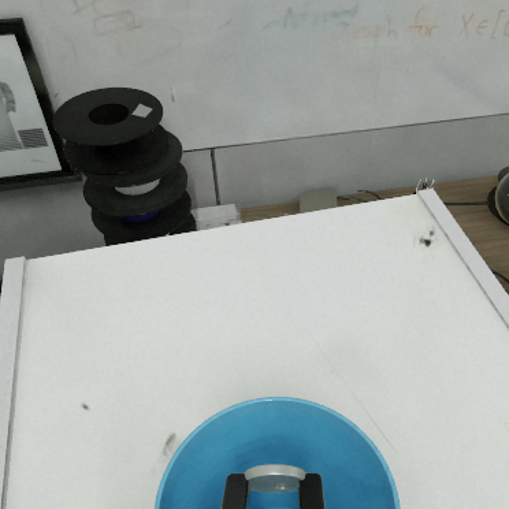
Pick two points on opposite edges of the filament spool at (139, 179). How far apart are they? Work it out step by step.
True span ≈ 19.6 cm
Opposite edges: (89, 202), (180, 162)
Apparent span = √((180 - 89)² + (202 - 162)²) = 99 px
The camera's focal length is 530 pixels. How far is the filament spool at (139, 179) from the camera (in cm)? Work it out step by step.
Distance = focal length · true span / apparent span = 530 · 19.6 / 99 = 104.9 cm
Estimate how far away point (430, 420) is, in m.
0.278
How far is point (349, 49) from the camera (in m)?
1.165
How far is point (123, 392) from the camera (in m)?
0.291
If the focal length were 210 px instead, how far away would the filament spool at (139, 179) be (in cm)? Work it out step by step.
Distance = focal length · true span / apparent span = 210 · 19.6 / 99 = 41.6 cm
